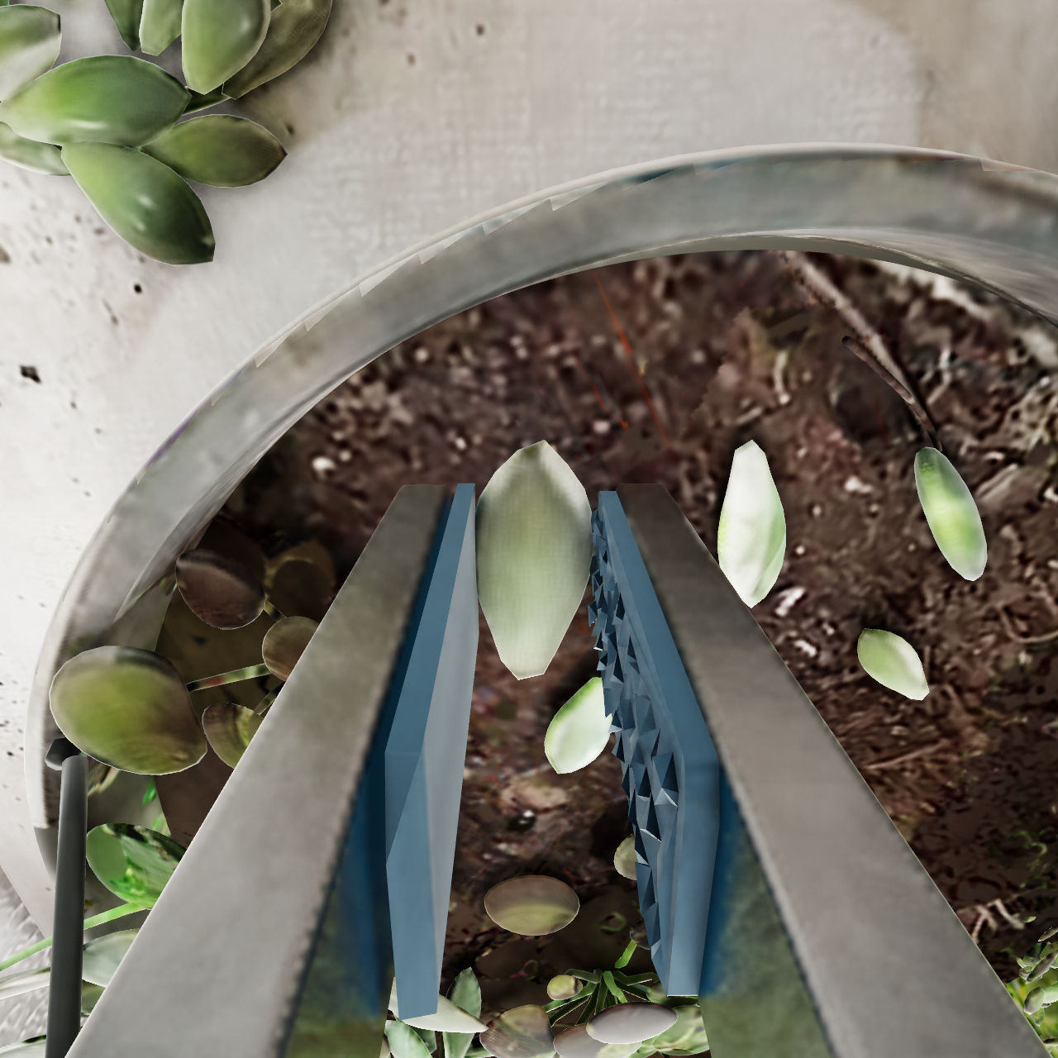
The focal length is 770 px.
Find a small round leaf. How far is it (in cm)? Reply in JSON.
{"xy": [530, 915], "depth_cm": 18.1}
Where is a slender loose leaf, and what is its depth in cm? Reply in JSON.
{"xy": [758, 562], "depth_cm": 13.7}
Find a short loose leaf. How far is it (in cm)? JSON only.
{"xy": [905, 669], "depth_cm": 15.1}
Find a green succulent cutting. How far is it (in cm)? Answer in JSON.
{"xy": [149, 212], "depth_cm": 16.9}
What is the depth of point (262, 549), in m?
0.14
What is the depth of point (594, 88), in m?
0.19
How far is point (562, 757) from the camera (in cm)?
15.6
